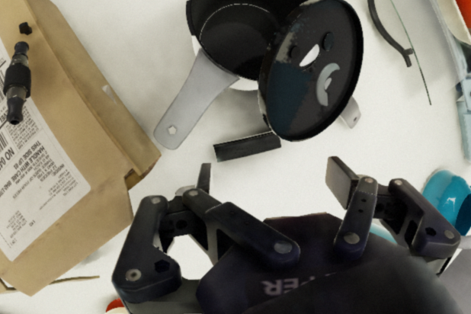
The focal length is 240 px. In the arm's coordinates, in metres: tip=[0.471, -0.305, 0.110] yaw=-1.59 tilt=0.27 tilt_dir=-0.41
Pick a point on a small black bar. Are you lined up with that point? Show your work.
Small black bar: pixel (228, 152)
Going straight down, the gripper lands at: (250, 153)
Gap right in the image ≈ -0.022 m
Gap up in the image ≈ 0.004 m
Image right, in the arm's axes = (cos(yaw), sin(yaw)) = (cos(-1.59), sin(-1.59)) = (-0.019, -1.000)
Image up, in the arm's axes = (-sin(yaw), cos(yaw)) = (1.000, -0.019)
Move = gap right × image right + gap up × image up = -0.022 × (-0.019, -1.000) + 0.004 × (1.000, -0.019) = (0.004, 0.022) m
New position = tip + move = (0.471, -0.305) + (0.004, 0.022) = (0.475, -0.283) m
Distance to move = √(0.004² + 0.022²) = 0.022 m
Lined up (within 0.02 m)? 0.022 ≥ 0.02, so no
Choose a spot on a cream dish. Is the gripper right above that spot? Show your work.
Cream dish: pixel (443, 10)
Going straight down, the gripper lands at: (250, 153)
Gap right in the image ≈ 0.295 m
Gap up in the image ≈ 0.182 m
Image right, in the arm's axes = (cos(yaw), sin(yaw)) = (cos(-1.59), sin(-1.59)) = (-0.019, -1.000)
Image up, in the arm's axes = (-sin(yaw), cos(yaw)) = (1.000, -0.019)
Move = gap right × image right + gap up × image up = 0.295 × (-0.019, -1.000) + 0.182 × (1.000, -0.019) = (0.176, -0.298) m
New position = tip + move = (0.471, -0.305) + (0.176, -0.298) = (0.647, -0.603) m
Distance to move = √(0.176² + (-0.298)²) = 0.346 m
Lined up (within 0.02 m)? 0.346 ≥ 0.02, so no
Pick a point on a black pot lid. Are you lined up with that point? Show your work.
Black pot lid: pixel (331, 33)
Going straight down, the gripper lands at: (250, 153)
Gap right in the image ≈ 0.058 m
Gap up in the image ≈ 0.099 m
Image right, in the arm's axes = (cos(yaw), sin(yaw)) = (cos(-1.59), sin(-1.59)) = (-0.019, -1.000)
Image up, in the arm's axes = (-sin(yaw), cos(yaw)) = (1.000, -0.019)
Move = gap right × image right + gap up × image up = 0.058 × (-0.019, -1.000) + 0.099 × (1.000, -0.019) = (0.098, -0.060) m
New position = tip + move = (0.471, -0.305) + (0.098, -0.060) = (0.569, -0.365) m
Distance to move = √(0.098² + (-0.060)²) = 0.115 m
Lined up (within 0.02 m)? 0.115 ≥ 0.02, so no
